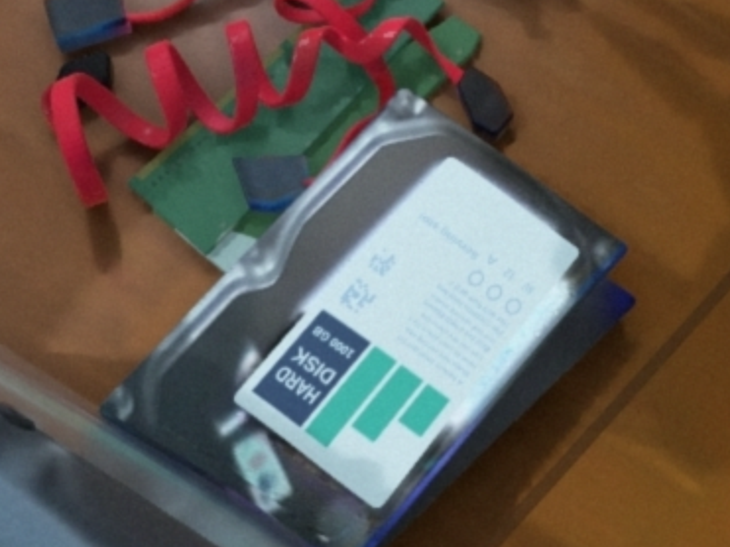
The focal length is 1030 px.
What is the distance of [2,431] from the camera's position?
0.712ft

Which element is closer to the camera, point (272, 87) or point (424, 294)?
point (424, 294)

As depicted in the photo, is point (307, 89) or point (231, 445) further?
point (307, 89)

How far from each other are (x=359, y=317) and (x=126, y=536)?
12.9cm

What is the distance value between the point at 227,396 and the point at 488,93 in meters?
0.156

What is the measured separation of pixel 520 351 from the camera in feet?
1.067

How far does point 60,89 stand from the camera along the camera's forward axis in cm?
35.4

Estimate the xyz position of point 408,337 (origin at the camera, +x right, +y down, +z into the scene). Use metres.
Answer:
(0.014, 0.020, 0.324)

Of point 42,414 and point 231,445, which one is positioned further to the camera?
point 231,445

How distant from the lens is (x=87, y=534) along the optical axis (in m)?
0.211

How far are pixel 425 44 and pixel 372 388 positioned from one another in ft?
0.471

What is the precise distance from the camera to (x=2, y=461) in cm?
21.5

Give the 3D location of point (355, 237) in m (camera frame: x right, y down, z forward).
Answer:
(-0.003, -0.012, 0.335)

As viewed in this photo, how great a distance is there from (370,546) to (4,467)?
0.417 feet

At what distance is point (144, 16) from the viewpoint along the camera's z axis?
0.397 meters

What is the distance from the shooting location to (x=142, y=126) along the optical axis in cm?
38.6

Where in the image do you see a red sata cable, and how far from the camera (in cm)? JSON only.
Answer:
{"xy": [494, 119], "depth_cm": 38.8}

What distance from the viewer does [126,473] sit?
0.238 metres
